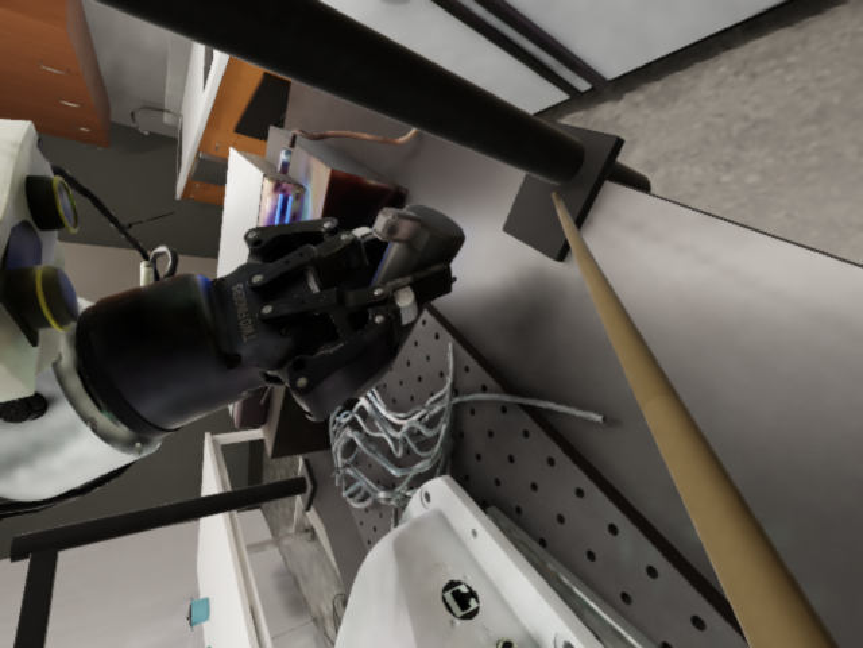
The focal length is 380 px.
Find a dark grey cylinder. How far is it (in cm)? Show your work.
Position in the image: (411, 250)
Edge pixels: (388, 245), (462, 245)
Size in pixels = 462 - 388 = 74 px
Physical size ≈ 4.4 cm
Distance = focal length * physical size / size in pixels = 380 * 4.4 / 74 = 22.6 cm
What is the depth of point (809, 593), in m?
0.166
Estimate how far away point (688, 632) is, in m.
0.190
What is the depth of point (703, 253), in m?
0.201
